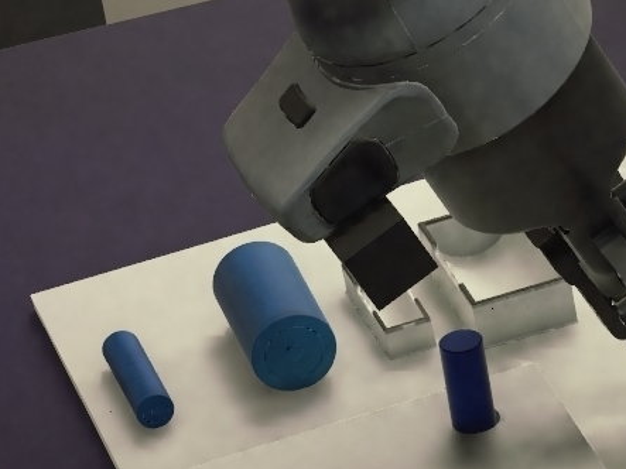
The point at (127, 65) is how far from the camera?
A. 7.2 ft
B. 4.3 ft
C. 12.3 ft
D. 2.5 ft
Answer:
A
The small blue cylinder @ (127, 360) is how far from the camera?
A. 3.7 ft
B. 6.5 ft
Answer:
B
The medium blue peg @ (468, 356) is how far from the camera?
A. 12.7 ft
B. 6.2 ft
Answer:
B
The large blue cylinder @ (281, 319) is how far from the camera?
A. 6.4 ft
B. 10.2 ft
Answer:
A
The point at (469, 91) is how far from the camera?
A. 5.7 ft
B. 2.8 ft
C. 11.9 ft
D. 1.3 ft
Answer:
A
The point at (137, 88) is how far from the camera?
A. 7.2 ft
B. 2.1 ft
C. 3.8 ft
Answer:
A
